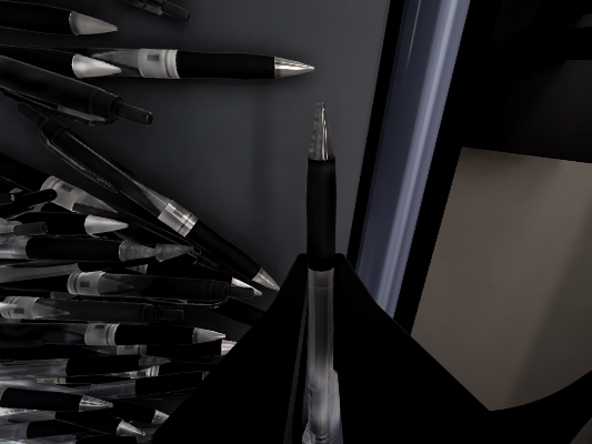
Which one is more distant from the lens: the spot at pixel (69, 312) or the black pen near (98, 106)? Answer: the spot at pixel (69, 312)
how far away is the spot at pixel (13, 299) from the camera in this shot Answer: roughly 20.1 cm
At what distance from the camera does the spot at pixel (350, 344) appear? Answer: roughly 8.6 cm
i need the depth for the spot at pixel (443, 380) Answer: roughly 6.6 cm
